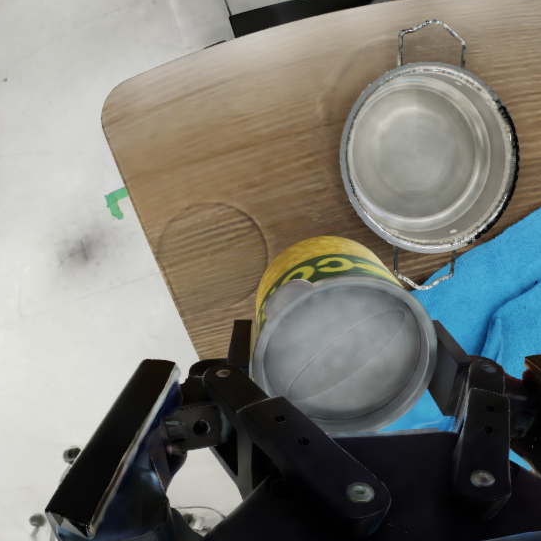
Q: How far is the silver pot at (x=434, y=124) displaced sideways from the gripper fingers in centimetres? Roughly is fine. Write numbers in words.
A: Seven centimetres right
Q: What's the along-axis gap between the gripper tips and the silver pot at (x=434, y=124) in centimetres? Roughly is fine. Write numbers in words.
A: Eight centimetres
